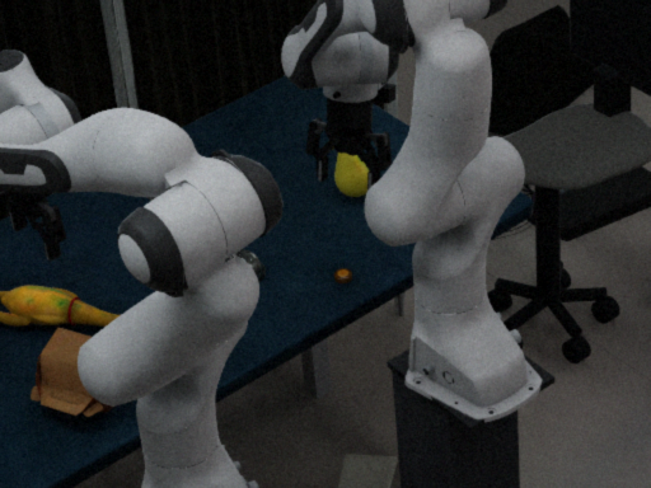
The segment joining the spot at pixel (x=132, y=394) and the yellow rubber chicken at (x=36, y=303) has a length of 64 centimeters.
The segment joining the spot at pixel (x=232, y=231) and the spot at pixel (x=328, y=384) has a length of 180 centimeters.
The segment joining the spot at pixel (x=78, y=420) and the spot at pixel (x=328, y=374) has a length of 112 centimeters.
The segment joining the spot at pixel (x=407, y=386) and the spot at pixel (x=369, y=18) has a length of 66 centimeters.
